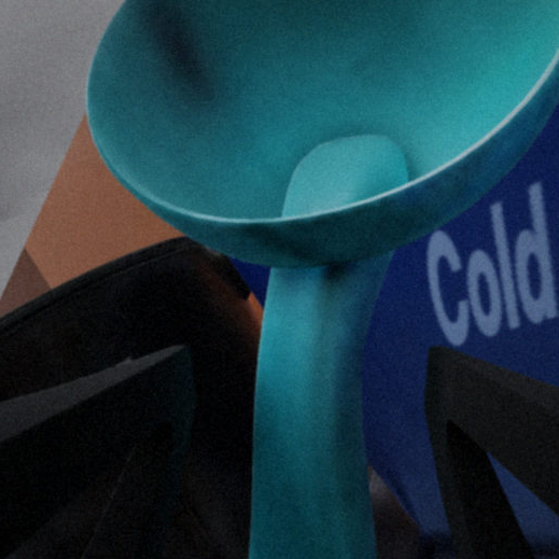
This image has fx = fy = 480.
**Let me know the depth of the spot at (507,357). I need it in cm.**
24.6 centimeters

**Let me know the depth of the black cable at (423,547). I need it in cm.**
37.6 centimeters

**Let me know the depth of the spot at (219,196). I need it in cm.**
11.9 centimeters

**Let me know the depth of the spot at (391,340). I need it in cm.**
29.5 centimeters

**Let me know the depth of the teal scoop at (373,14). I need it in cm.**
12.7 centimeters

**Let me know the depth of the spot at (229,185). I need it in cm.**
12.4 centimeters

